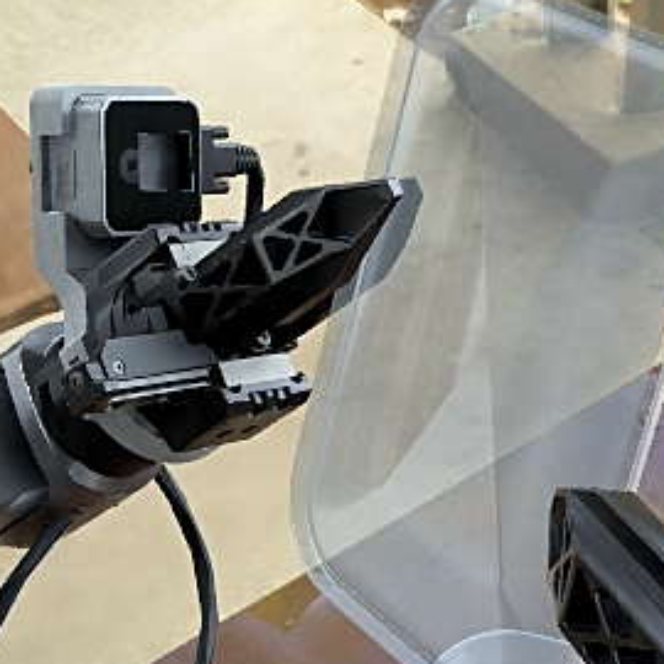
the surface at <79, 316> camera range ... 53.2 cm
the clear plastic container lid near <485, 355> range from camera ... 45.4 cm
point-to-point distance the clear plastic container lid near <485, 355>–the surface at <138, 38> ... 199.9 cm
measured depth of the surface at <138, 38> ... 239.2 cm
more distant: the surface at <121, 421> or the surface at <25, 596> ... The surface at <25, 596>
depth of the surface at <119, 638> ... 165.9 cm
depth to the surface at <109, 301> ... 52.7 cm
